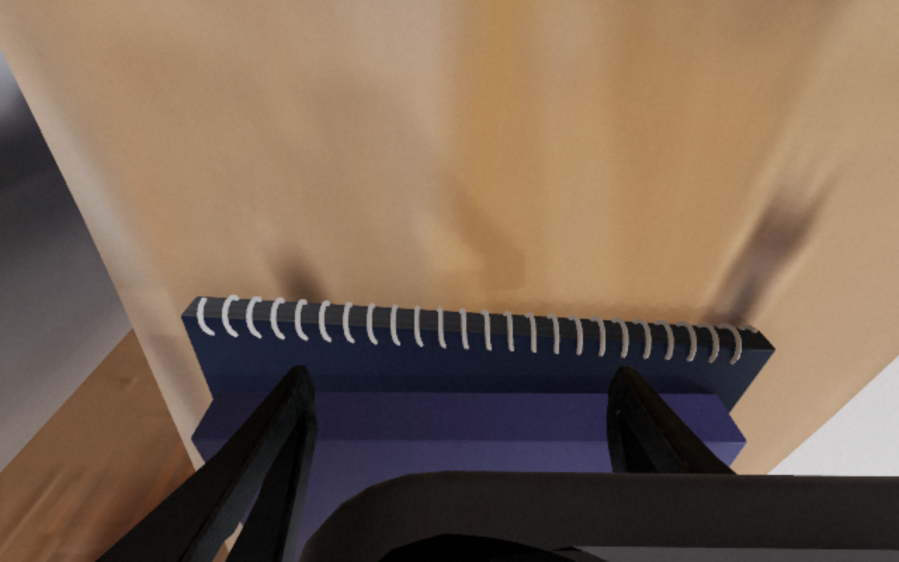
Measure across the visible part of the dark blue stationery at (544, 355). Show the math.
Actual size ≈ 21.4 cm
Edge pixels: (192, 346), (766, 361)
Apparent size = √((766 - 192)² + (361 - 346)²) = 574 px
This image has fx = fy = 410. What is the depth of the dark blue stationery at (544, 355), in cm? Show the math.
Distance = focal length · actual size / apparent size = 410 · 21.4 / 574 = 15.3 cm
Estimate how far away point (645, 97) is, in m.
0.113
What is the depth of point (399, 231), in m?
0.137
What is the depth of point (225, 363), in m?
0.157
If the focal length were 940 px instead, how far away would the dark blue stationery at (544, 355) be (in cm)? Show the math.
Distance = focal length · actual size / apparent size = 940 · 21.4 / 574 = 35.0 cm
